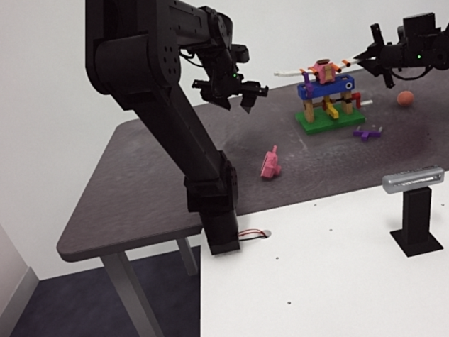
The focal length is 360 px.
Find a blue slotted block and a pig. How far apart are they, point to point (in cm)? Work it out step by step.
Blue slotted block: pixel (334, 87), depth ≈ 96.1 cm
Pig: pixel (323, 67), depth ≈ 93.4 cm
Offset in the image plane ≈ 6.0 cm
Depth offset = 96.1 - 93.4 = 2.7 cm
Distance = √(offset in the image plane² + depth offset²) = √(6.0² + 2.7²) = 6.6 cm
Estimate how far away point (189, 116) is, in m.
0.464
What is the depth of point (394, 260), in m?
0.553
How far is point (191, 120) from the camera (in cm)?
47.3
